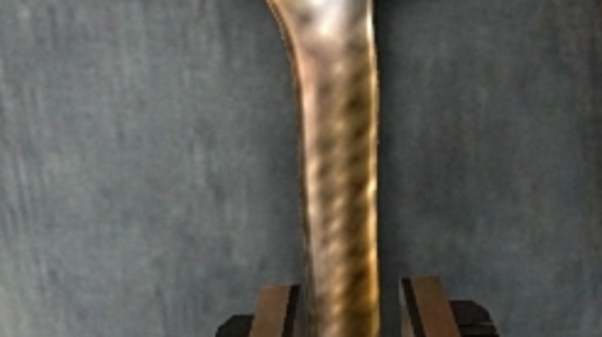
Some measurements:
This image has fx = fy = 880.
Input: At what distance from the camera does pixel [571, 32] appear?
Options: 160 mm | 41 mm | 21 mm | 81 mm
Output: 160 mm
Input: At what distance from the camera does pixel [37, 238] appear?
Options: 175 mm | 86 mm
Output: 175 mm
Input: At what distance from the camera does pixel [351, 84] appear?
Options: 144 mm | 275 mm
Output: 144 mm
